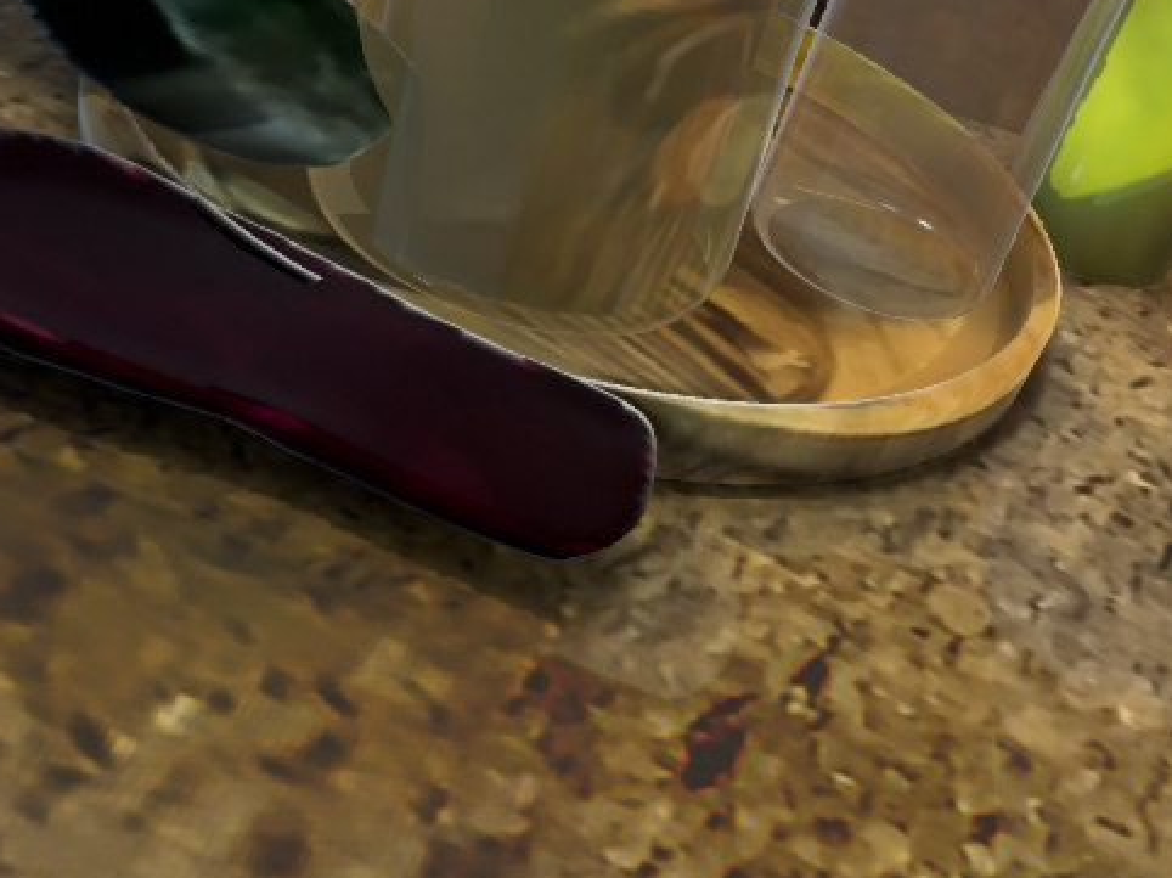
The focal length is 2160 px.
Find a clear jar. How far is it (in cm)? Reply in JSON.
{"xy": [879, 198], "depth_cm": 55.4}
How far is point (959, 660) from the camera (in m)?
0.474
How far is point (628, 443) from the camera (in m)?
0.461
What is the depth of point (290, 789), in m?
0.385
